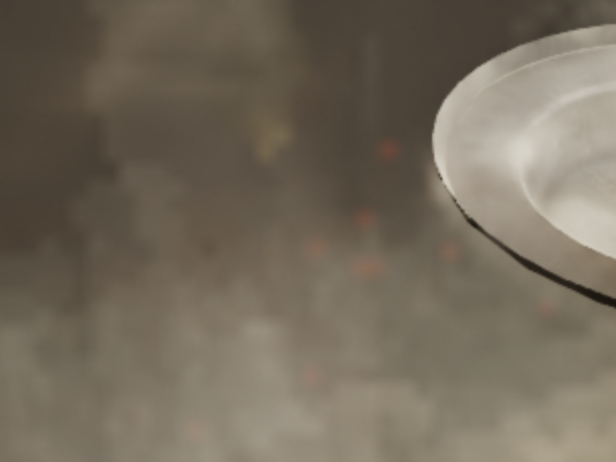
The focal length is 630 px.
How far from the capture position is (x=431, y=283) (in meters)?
0.09

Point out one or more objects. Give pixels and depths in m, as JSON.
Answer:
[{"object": "small round dish", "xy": [524, 168], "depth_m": 0.127}]

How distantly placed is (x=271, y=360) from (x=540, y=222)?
0.175 feet

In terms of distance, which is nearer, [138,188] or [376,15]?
[138,188]

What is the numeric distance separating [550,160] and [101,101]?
103 millimetres

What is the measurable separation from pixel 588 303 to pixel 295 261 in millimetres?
44

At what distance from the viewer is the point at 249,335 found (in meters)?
0.09

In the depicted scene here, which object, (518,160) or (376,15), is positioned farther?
(376,15)

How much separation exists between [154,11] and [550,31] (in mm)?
112

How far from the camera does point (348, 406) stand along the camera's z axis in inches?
3.07

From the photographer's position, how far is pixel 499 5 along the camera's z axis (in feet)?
0.55

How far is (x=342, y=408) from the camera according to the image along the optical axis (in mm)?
78

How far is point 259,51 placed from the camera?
162mm

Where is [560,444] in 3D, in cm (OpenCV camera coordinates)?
(2.9, 2.4, 7.0)

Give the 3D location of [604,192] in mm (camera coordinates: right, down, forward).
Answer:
(66, -9, 137)

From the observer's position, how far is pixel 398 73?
5.77 inches

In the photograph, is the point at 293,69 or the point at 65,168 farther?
the point at 293,69

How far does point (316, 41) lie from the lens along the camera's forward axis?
0.536 feet
